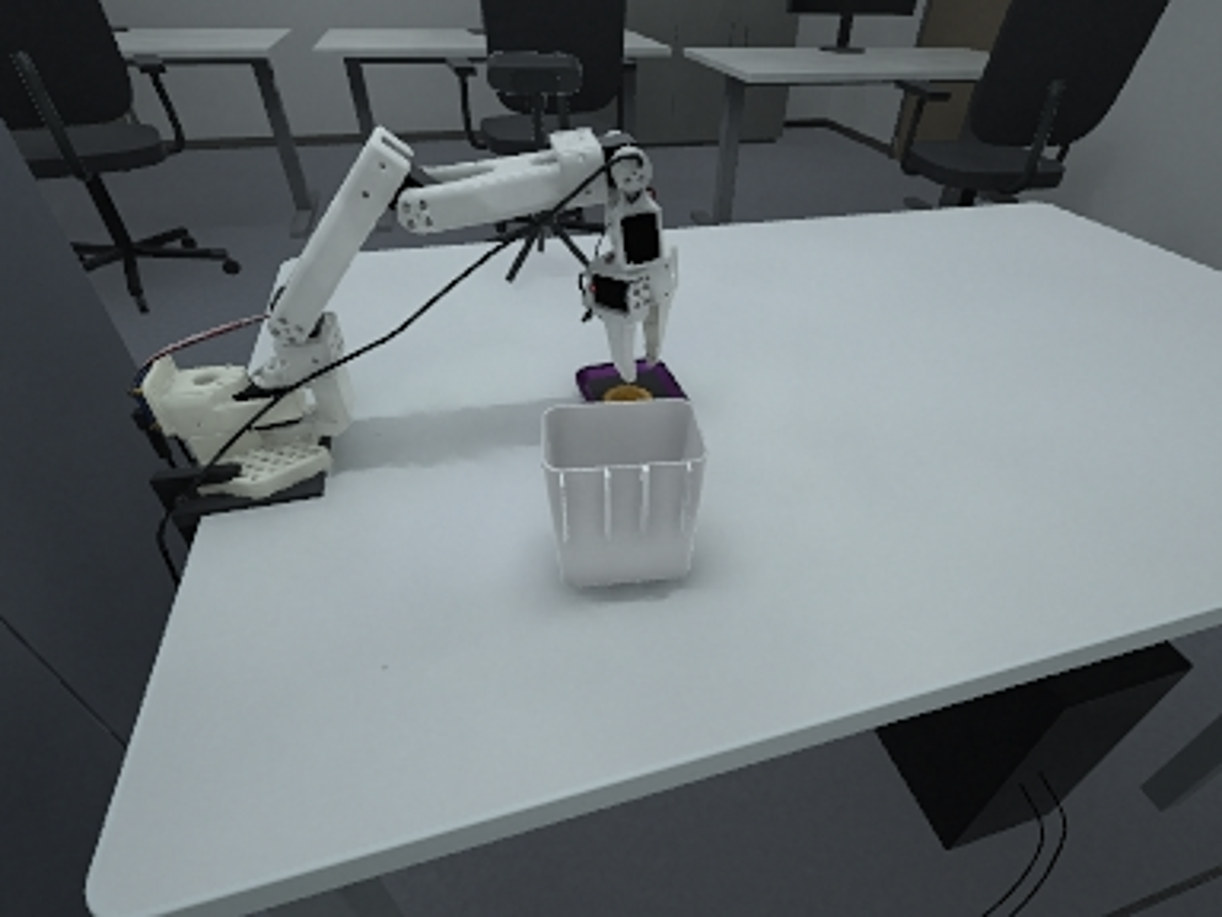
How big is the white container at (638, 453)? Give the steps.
True size ~ 11.5 cm
Opposite edges: (621, 401), (633, 582)
Size in the image = sqrt((633 - 621)**2 + (582 - 401)**2) = 181 px
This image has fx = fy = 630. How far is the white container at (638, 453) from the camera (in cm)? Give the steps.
Depth = focal length * true size / size in the image = 630 * 11.5 / 181 = 40.0 cm
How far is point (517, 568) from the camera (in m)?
0.42
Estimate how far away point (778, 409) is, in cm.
57.2
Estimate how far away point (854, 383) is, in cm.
61.0
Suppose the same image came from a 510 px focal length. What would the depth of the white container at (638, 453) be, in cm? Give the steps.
Depth = focal length * true size / size in the image = 510 * 11.5 / 181 = 32.4 cm
